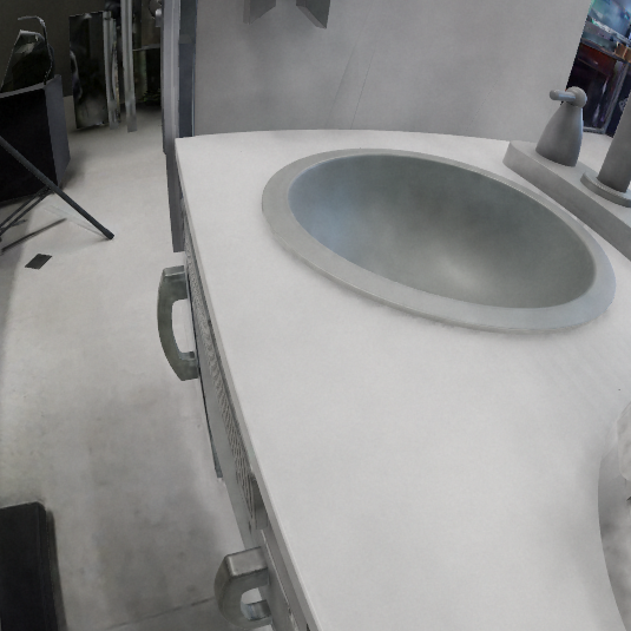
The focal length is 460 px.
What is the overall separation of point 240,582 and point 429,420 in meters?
0.14

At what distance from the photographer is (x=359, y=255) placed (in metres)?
0.26

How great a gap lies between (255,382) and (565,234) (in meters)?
0.19

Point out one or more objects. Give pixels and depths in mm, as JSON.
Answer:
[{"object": "tap knob", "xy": [556, 138], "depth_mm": 252}, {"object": "toy sink bowl", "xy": [387, 222], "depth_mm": 267}]

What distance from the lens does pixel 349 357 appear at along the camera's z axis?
12.5 cm

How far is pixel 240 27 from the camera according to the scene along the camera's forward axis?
23.0 cm

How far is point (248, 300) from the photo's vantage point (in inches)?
5.55

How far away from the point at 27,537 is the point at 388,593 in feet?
1.82

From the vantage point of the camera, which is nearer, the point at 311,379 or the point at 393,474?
the point at 393,474

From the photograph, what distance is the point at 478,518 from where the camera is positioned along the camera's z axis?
0.290 feet

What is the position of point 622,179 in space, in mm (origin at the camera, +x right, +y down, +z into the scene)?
(173, -84, 217)

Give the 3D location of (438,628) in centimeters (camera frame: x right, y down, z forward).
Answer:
(2.2, 5.8, 6.9)

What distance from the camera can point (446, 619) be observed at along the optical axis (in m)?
0.07

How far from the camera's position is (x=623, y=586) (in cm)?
7.0

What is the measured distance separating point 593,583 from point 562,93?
25.9 cm

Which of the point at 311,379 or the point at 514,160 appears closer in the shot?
the point at 311,379

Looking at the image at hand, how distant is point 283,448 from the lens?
0.328ft

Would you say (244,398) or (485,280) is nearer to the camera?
(244,398)
